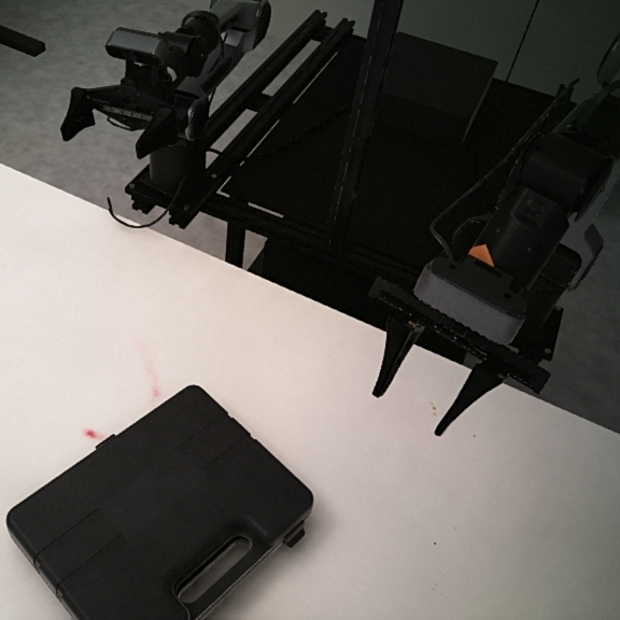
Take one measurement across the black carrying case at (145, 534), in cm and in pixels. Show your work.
Real size ≈ 26.9 cm
Edges: (59, 600), (262, 445)
Size in pixels = √((262 - 59)² + (600 - 445)²) = 255 px
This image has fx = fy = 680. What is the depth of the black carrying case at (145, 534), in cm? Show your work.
Distance from the camera = focal length · real size / size in pixels = 680 · 26.9 / 255 = 71.7 cm
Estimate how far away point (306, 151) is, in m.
1.311
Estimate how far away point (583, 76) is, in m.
2.150
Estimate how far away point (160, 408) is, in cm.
82.4
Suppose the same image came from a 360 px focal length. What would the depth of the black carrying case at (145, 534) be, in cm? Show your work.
Distance from the camera = focal length · real size / size in pixels = 360 · 26.9 / 255 = 38.0 cm
